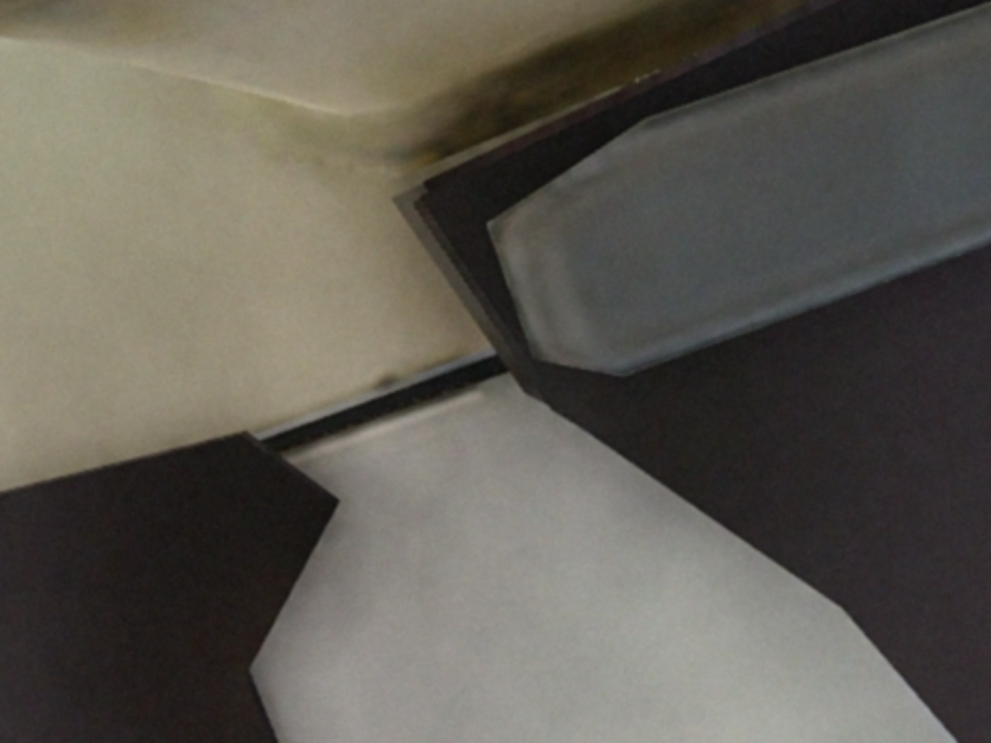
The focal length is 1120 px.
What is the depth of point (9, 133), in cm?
15.3
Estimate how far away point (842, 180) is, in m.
0.09
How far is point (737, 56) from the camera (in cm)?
12.0
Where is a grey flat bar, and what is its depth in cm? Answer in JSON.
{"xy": [737, 257], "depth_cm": 9.6}
